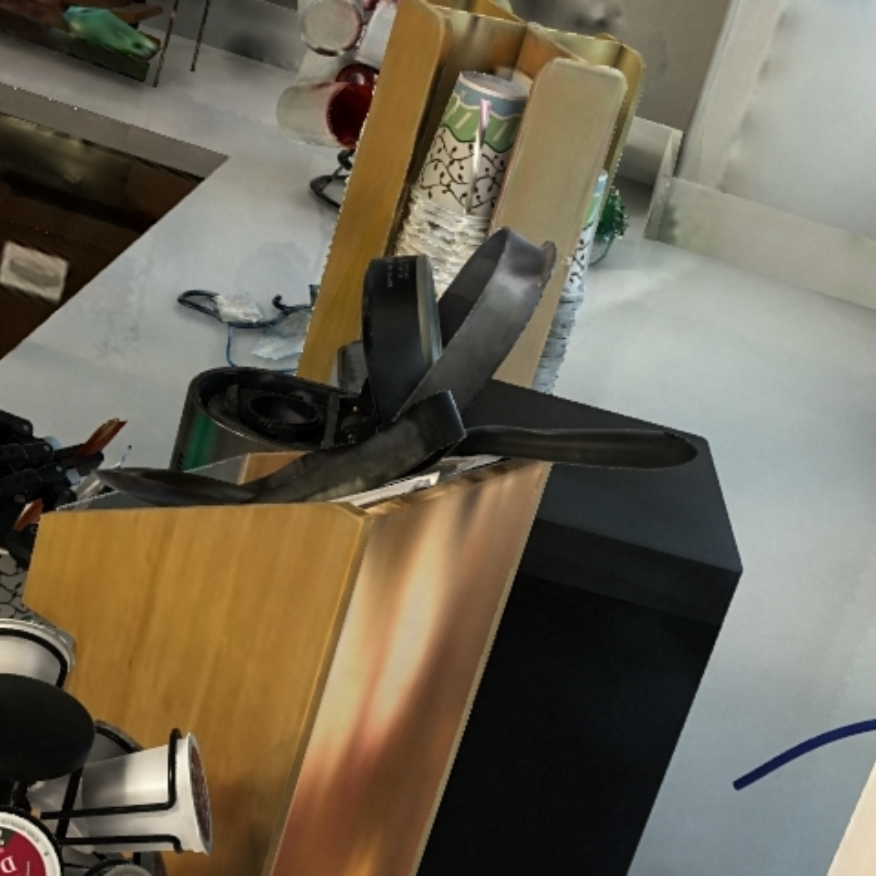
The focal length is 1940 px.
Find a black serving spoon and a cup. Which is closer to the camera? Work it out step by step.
Black serving spoon: at (504, 444), depth ≈ 94.8 cm
Cup: at (444, 157), depth ≈ 167.4 cm
Compare the depths: 94.8 < 167.4
Answer: black serving spoon
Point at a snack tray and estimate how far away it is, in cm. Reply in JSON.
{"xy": [48, 35], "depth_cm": 297.8}
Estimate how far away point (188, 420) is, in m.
1.208
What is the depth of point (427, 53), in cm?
166.8
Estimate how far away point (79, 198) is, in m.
2.817
